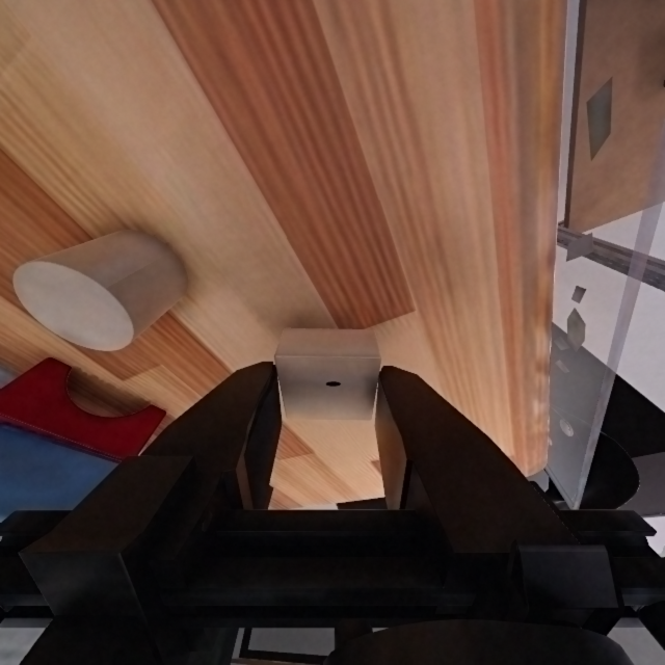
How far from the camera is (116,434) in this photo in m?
0.12

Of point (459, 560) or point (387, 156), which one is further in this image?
point (387, 156)

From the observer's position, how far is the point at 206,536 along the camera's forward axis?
0.03 meters

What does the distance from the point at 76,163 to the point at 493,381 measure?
0.17m

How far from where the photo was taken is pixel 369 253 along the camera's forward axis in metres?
0.08

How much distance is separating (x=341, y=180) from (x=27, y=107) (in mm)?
83

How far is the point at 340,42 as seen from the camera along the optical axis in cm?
5.3

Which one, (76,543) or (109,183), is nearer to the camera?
(76,543)

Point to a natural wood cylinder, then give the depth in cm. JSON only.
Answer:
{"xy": [74, 302], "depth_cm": 6.2}

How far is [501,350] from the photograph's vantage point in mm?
103

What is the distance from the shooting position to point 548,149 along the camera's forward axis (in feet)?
0.20

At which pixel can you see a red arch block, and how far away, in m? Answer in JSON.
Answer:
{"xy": [46, 387], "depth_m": 0.110}

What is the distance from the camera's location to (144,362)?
117mm

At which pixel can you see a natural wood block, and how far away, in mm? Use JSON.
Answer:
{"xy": [330, 373], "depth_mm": 69}

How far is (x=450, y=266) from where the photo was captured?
82mm

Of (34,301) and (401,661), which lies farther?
(34,301)

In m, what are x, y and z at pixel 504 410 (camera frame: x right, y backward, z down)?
(0.092, -0.127, 0.042)

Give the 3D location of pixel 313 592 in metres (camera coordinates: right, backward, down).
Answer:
(-0.002, -0.030, 0.032)

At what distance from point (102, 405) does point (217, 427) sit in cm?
15.1
